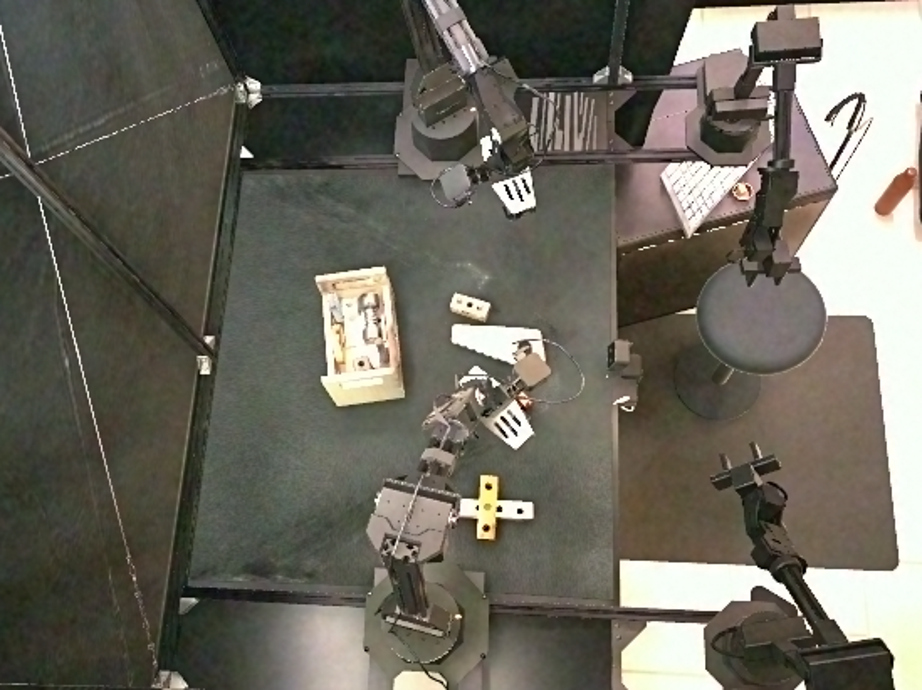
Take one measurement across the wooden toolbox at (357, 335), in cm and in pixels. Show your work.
True span ≈ 23.4 cm
Endpoints: (351, 272), (365, 402)
Apparent span = √((365 - 351)² + (402 - 272)²) = 131 px
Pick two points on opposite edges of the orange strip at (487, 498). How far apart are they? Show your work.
True span ≈ 10.9 cm
Endpoints: (485, 538), (489, 475)
Apparent span = √((489 - 485)² + (538 - 475)²) = 63 px
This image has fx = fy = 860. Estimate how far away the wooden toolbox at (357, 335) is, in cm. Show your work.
Distance from the camera = focal length × true span / apparent span = 860 × 23.4 / 131 = 153.6 cm
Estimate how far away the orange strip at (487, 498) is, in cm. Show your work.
Distance from the camera = focal length × true span / apparent span = 860 × 10.9 / 63 = 148.8 cm
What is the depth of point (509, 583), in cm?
144.8
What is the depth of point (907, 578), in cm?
208.5
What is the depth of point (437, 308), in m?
1.616
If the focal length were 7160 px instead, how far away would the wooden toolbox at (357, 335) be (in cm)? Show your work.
Distance from the camera = focal length × true span / apparent span = 7160 × 23.4 / 131 = 1279.0 cm
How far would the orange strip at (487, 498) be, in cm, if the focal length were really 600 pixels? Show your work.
Distance from the camera = focal length × true span / apparent span = 600 × 10.9 / 63 = 103.8 cm
